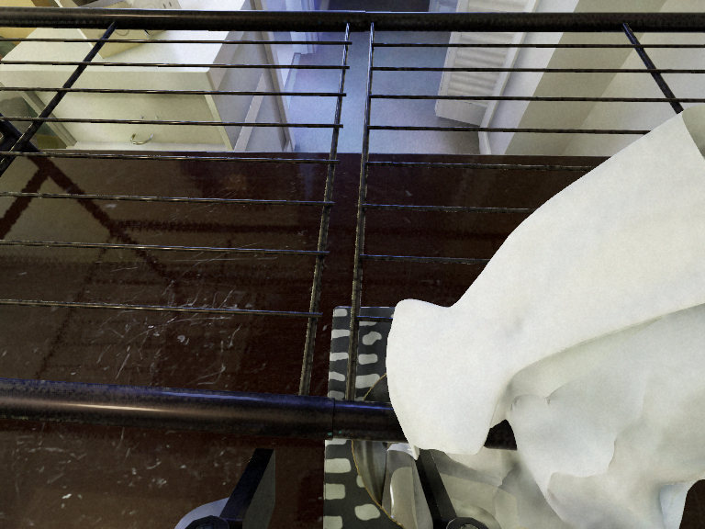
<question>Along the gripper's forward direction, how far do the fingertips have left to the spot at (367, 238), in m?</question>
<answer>0.198 m</answer>
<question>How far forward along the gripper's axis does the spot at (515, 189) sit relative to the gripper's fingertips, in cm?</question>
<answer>22.5 cm</answer>
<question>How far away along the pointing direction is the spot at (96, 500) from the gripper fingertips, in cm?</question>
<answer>9.7 cm</answer>
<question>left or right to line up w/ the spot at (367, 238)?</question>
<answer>Right</answer>
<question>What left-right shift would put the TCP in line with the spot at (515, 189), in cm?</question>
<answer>17.9 cm right</answer>
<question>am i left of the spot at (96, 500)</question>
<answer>No</answer>
